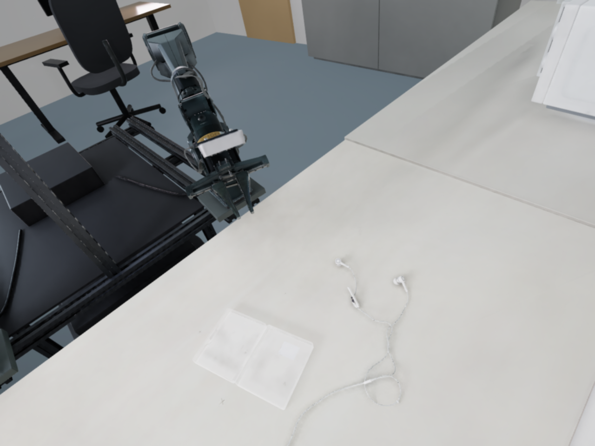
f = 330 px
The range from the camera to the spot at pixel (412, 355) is 521 mm.
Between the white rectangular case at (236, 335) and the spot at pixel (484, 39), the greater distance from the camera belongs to the spot at pixel (484, 39).
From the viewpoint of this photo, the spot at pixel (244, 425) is 488 mm away.
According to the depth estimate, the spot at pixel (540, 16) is 1410 mm from the camera.
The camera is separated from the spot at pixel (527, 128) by 875 mm.
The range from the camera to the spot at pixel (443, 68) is 1207 mm.
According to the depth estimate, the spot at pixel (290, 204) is 818 mm from the camera.
